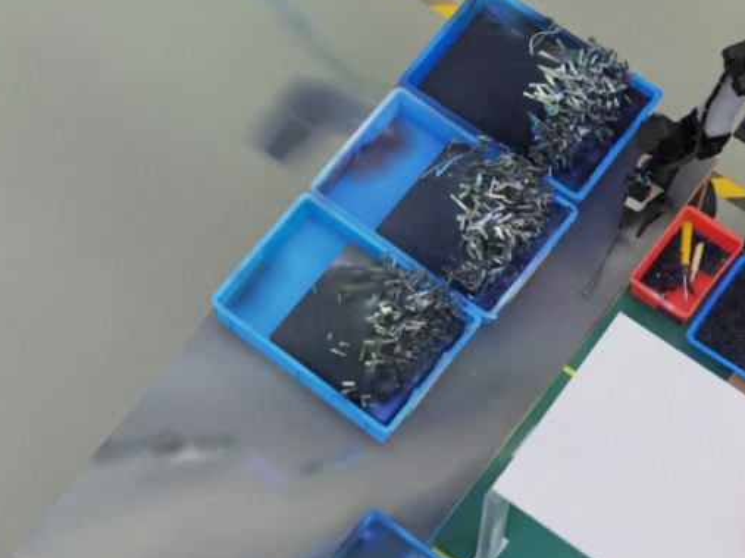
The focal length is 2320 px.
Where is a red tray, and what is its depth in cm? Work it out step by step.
Pixel: (711, 228)
Endpoints: (652, 306), (716, 222)
Apparent span = √((716 - 652)² + (306 - 222)²) = 106 px
Real span ≈ 20.1 cm
Depth = focal length · real span / apparent span = 2320 · 20.1 / 106 = 439.9 cm
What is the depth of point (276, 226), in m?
4.38
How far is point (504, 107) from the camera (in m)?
4.43
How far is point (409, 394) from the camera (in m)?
4.28
